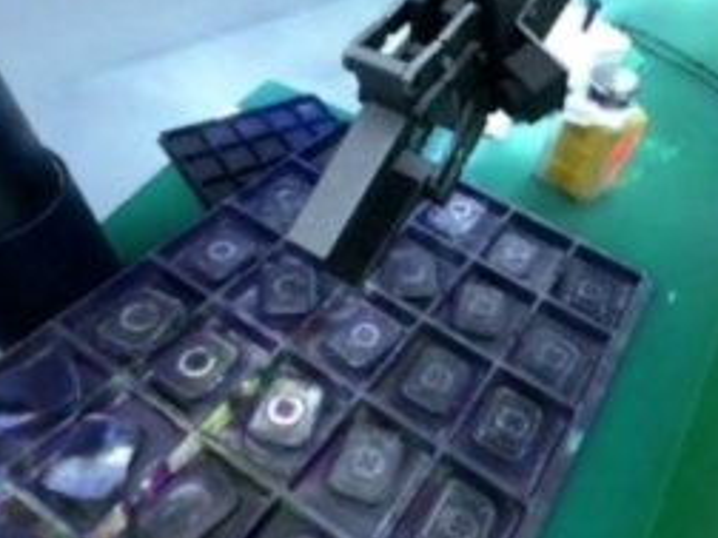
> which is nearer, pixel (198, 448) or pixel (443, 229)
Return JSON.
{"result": "pixel (198, 448)"}
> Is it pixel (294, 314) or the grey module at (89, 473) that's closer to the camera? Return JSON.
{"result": "grey module at (89, 473)"}
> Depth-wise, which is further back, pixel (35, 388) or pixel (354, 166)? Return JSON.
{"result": "pixel (35, 388)"}
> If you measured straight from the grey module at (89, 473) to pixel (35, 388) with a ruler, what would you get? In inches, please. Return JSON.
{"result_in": 2.7}
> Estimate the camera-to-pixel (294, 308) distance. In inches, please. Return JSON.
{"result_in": 14.4}
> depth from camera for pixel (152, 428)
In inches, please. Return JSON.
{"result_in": 12.5}
